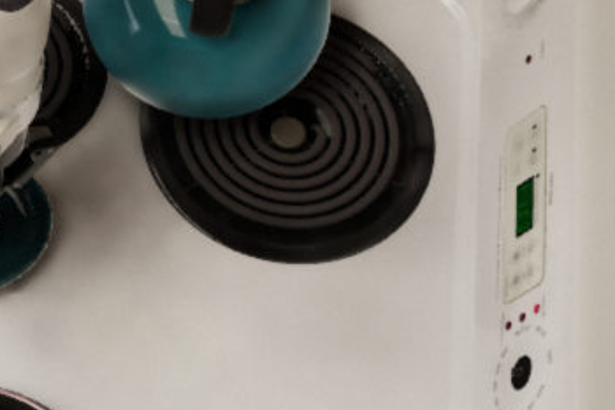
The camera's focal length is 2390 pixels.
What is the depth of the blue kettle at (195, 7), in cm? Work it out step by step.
Physical size: about 20.4 cm
Endpoints: (82, 7), (330, 7)
Apparent size = 330 - 82 = 248 px
Depth = focal length * physical size / apparent size = 2390 * 20.4 / 248 = 196.6 cm
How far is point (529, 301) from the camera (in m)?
1.737
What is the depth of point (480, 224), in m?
1.836
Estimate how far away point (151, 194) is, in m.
1.954
